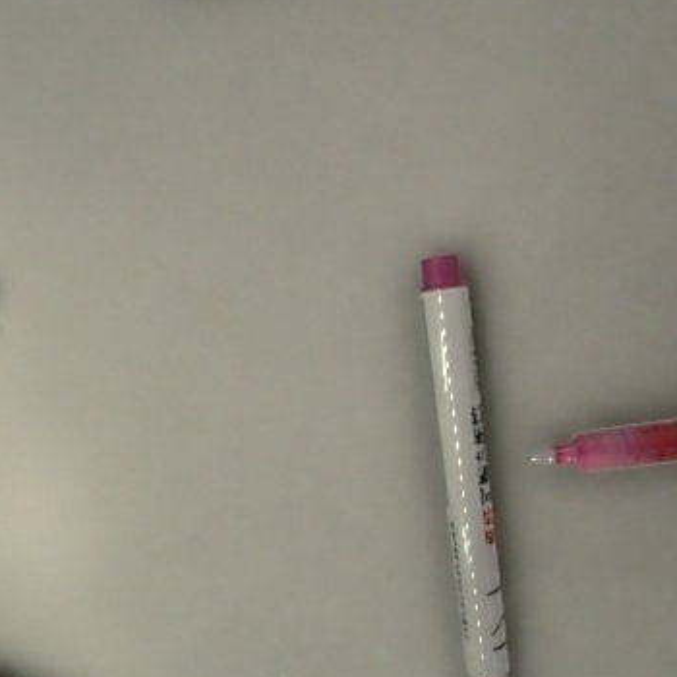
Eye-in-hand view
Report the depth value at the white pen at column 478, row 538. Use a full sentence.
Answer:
The distance between the lens and the white pen at column 478, row 538 is 17.8 cm.
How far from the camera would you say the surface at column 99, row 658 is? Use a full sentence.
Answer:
The distance from the camera to the surface at column 99, row 658 is 18.7 cm.
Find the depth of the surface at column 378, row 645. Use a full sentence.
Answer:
The surface at column 378, row 645 lies at roughly 18.9 cm from the camera.
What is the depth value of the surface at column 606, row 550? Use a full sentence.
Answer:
Looking through the camera, the surface at column 606, row 550 is about 19.0 cm away.
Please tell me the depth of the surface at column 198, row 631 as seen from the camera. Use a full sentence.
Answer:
The surface at column 198, row 631 has a depth from the camera of 18.7 cm.
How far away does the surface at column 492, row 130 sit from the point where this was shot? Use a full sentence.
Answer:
Seen from the camera, the surface at column 492, row 130 lies at a depth of 18.7 cm.
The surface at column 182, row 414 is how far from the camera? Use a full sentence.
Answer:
The photo places the surface at column 182, row 414 at a depth of 18.6 cm.
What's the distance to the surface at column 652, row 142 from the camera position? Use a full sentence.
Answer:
The surface at column 652, row 142 has a depth from the camera of 18.8 cm.
